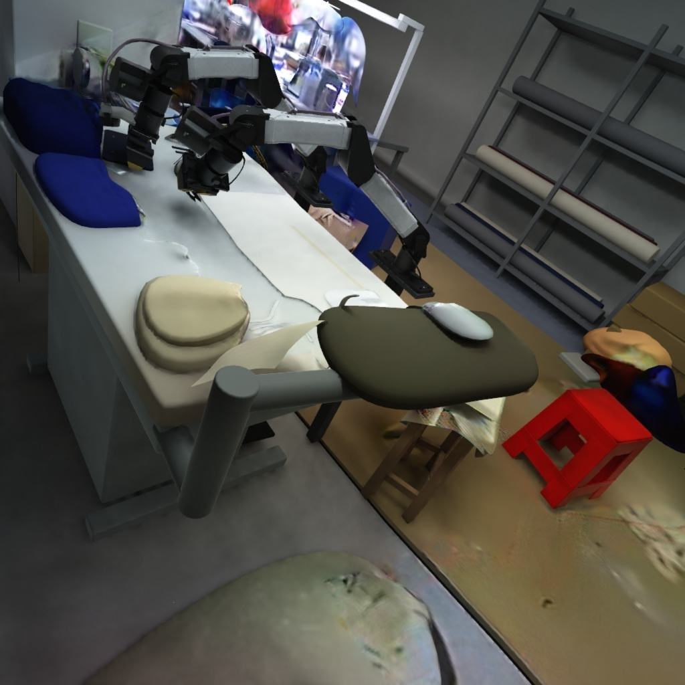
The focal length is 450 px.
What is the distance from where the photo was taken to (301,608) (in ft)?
3.50

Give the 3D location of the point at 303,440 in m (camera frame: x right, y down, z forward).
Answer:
(-0.142, 0.356, 1.640)

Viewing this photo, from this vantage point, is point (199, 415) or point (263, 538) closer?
point (199, 415)

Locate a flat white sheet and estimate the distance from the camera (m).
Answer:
(313, 255), 1.133 m

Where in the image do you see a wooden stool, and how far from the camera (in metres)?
[413, 510], 1.473 metres

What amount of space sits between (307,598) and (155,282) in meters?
0.83

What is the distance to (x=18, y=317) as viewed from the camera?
62.10 inches

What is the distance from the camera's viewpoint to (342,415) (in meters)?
1.79

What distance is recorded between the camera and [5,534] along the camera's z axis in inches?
42.10

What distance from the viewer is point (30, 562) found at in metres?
1.05

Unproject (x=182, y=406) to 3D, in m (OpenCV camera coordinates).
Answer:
(-0.224, 0.090, 0.634)

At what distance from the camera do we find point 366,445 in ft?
5.62

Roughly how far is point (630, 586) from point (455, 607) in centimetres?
74.4

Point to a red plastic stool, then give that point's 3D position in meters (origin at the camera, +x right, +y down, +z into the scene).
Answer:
[617,437], at (1.002, 0.345, 1.644)

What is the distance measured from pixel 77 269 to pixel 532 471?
1846mm

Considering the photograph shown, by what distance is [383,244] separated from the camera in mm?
2838

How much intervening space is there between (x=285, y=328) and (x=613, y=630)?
5.193 feet

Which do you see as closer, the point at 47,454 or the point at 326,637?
the point at 326,637

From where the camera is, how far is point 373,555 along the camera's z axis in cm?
139.2

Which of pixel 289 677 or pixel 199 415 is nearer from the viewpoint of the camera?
pixel 199 415
